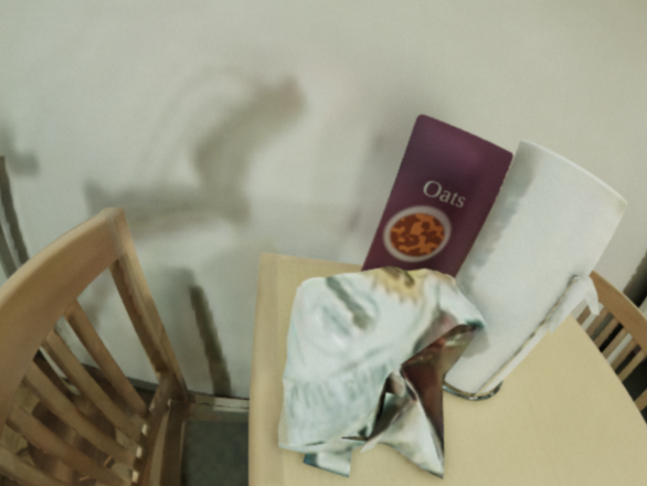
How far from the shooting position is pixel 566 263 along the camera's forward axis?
196 mm

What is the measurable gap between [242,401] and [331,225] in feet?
1.405

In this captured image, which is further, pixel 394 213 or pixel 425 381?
pixel 394 213

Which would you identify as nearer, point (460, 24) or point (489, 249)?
point (489, 249)

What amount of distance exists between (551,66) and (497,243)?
493 mm

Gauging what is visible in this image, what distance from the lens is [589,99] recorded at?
418 millimetres

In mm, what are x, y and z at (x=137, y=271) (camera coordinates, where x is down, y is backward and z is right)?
(38, -331, -251)

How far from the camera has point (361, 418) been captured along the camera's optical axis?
0.203 meters

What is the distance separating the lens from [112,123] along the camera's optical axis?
1.234ft

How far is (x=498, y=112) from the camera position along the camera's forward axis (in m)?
0.440

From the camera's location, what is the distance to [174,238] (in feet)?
1.688

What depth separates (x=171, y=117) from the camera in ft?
1.295

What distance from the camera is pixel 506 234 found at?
0.240 m

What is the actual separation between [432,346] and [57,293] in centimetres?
40.8

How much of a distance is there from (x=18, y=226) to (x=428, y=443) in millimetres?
934

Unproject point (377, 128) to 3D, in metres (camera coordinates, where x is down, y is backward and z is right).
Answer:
(-0.190, -0.448, 0.089)

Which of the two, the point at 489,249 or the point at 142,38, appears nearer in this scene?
the point at 489,249
